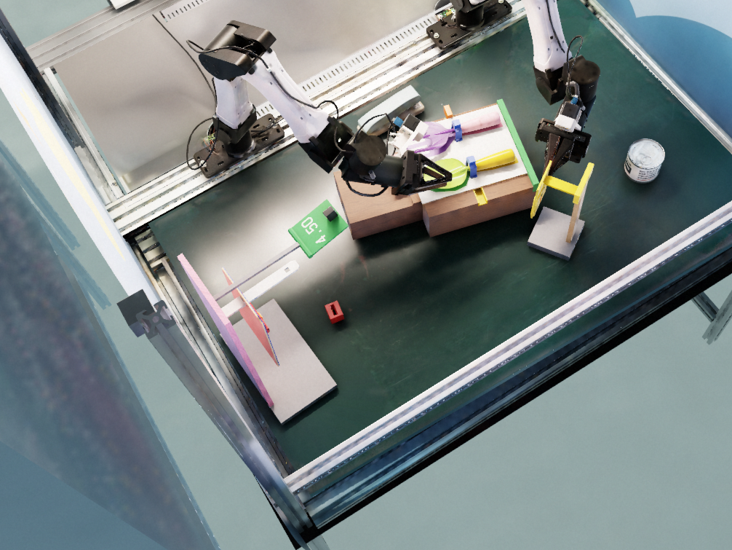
### What's the depth of pixel (342, 363) in this frame in m? No need to be exact. Tell me briefly.
Estimated at 1.8 meters.

### Which is closer: pixel (217, 387), the sign stand at (554, 237)? Tell me briefly.
Pixel (217, 387) is in front.

### What's the z-distance of pixel (602, 2) from the camera in m? No need to be exact. Tell me briefly.
That's 2.2 meters.

### Report the depth value at pixel (701, 250). Measure in m. No need to be exact. Tell me briefly.
1.9 meters from the camera.

